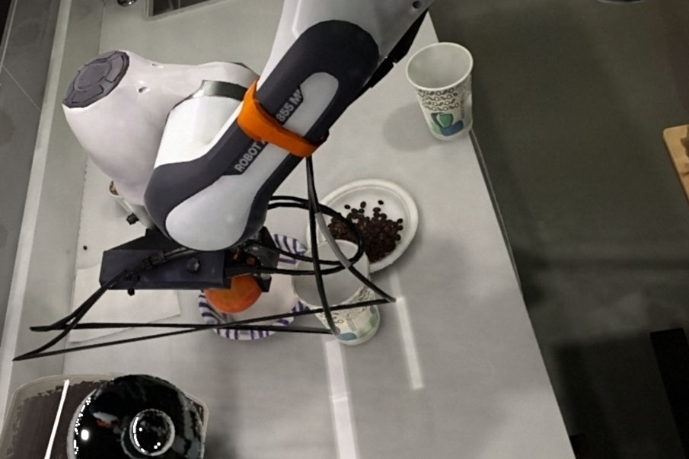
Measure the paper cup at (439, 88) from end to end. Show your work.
Real span ≈ 13.3 cm
Endpoints: (439, 42), (439, 138)
Apparent span = 138 - 42 = 96 px
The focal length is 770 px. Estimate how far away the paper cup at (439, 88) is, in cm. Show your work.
Distance from the camera = focal length × real span / apparent span = 770 × 13.3 / 96 = 106.7 cm
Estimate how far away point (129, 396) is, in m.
0.731
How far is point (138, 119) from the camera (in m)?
0.667
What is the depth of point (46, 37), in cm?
122.7
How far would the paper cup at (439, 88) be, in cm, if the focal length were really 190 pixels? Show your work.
Distance from the camera = focal length × real span / apparent span = 190 × 13.3 / 96 = 26.3 cm
